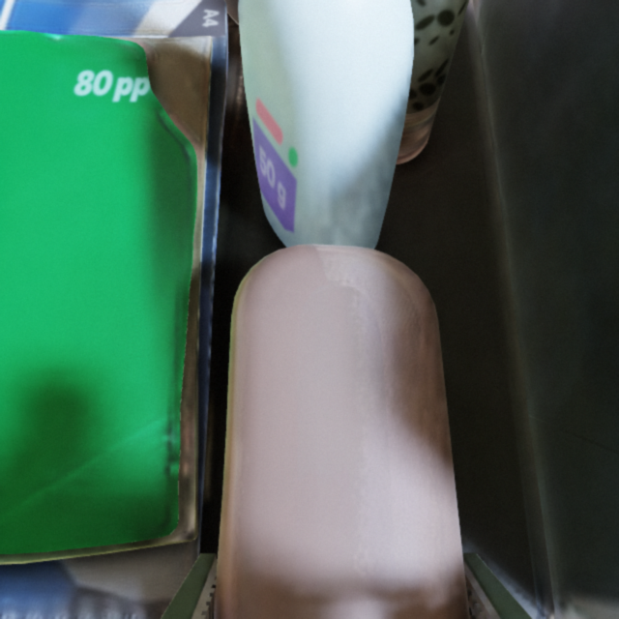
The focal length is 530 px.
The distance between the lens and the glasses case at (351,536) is 13.4 centimetres.
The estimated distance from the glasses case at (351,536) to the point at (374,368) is 4.5 centimetres.
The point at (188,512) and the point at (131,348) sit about 6.7 centimetres from each other.
